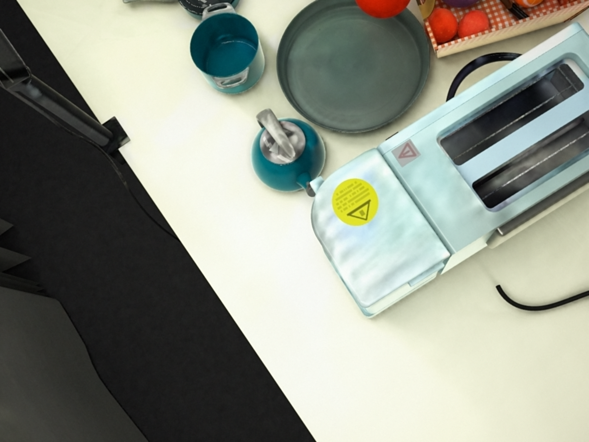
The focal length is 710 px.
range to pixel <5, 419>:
1.29 m
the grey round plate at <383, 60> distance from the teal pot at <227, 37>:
0.27 m
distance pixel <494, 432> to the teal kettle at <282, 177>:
0.49 m
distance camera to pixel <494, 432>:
1.04 m
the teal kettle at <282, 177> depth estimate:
1.11 m
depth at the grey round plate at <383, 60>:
1.18 m
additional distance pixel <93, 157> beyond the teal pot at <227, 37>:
0.84 m
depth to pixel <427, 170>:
0.93 m
